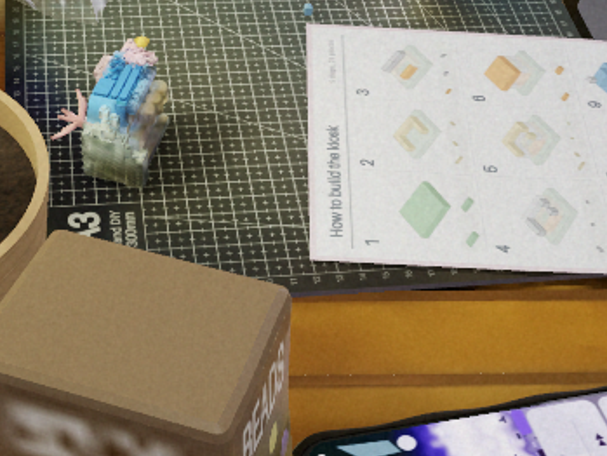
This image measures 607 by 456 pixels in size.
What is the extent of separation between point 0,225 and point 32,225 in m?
0.017

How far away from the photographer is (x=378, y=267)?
1.701 ft

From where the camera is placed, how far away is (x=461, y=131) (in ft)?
1.918

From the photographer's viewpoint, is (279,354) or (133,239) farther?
(133,239)

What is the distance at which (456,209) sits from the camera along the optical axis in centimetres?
54.5

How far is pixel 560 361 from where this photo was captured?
0.495 m

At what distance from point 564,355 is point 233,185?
164 mm

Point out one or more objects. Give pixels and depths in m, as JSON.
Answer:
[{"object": "instruction sheet", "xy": [564, 127], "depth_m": 0.592}]

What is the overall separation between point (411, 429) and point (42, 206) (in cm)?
15.8

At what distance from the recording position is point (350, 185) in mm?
551

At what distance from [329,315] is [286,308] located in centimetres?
17.7

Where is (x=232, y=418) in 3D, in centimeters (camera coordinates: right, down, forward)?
(-1.8, 4.7, 29.5)

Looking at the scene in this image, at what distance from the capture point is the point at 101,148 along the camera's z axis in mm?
528

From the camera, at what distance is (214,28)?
0.632 metres

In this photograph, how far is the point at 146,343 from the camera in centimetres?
31.1

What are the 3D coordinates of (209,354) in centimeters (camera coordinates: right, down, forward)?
(-2.4, 3.3, 30.9)
